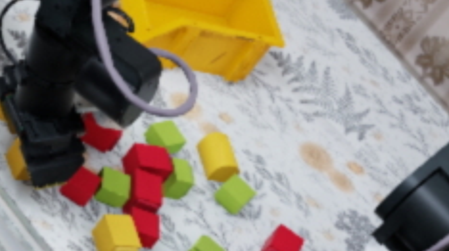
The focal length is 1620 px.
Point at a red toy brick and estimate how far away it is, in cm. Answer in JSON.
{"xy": [158, 158], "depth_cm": 172.6}
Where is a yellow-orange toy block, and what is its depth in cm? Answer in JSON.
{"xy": [219, 156], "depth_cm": 177.8}
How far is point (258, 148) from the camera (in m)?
1.86
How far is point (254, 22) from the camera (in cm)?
192.7
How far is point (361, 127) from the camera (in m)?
1.97
